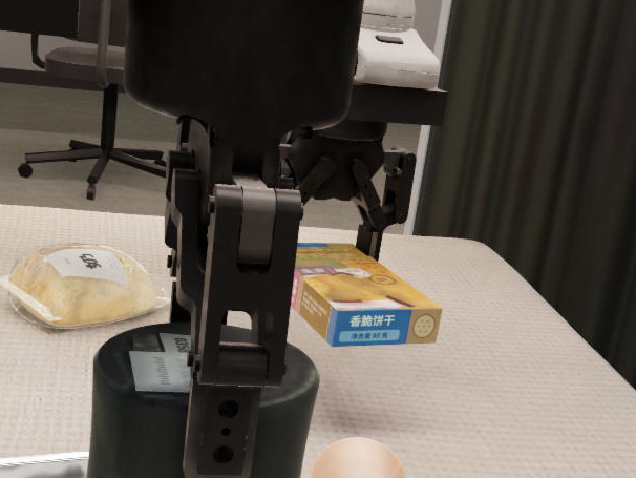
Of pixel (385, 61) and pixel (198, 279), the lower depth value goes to pixel (198, 279).
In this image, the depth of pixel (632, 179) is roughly 155.0 cm.
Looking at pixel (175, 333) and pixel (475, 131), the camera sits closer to pixel (175, 333).
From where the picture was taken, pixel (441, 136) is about 167.2 cm away.
